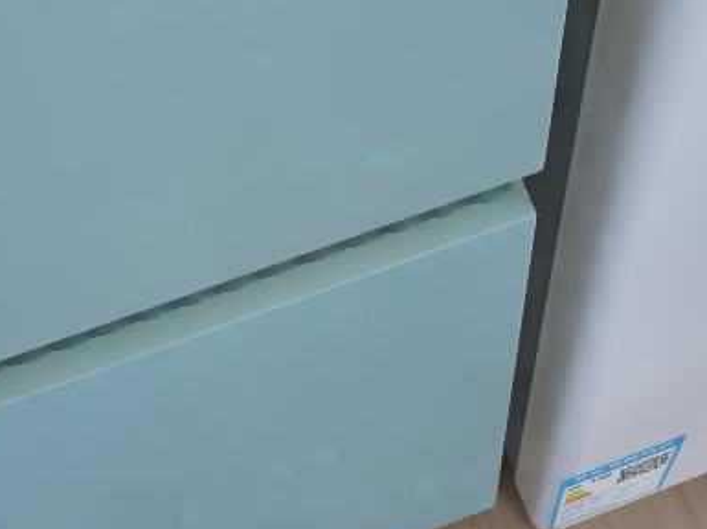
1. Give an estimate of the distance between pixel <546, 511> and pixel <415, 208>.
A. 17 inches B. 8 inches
A
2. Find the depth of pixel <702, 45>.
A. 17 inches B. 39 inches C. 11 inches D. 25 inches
A
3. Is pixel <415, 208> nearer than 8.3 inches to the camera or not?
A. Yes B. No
B
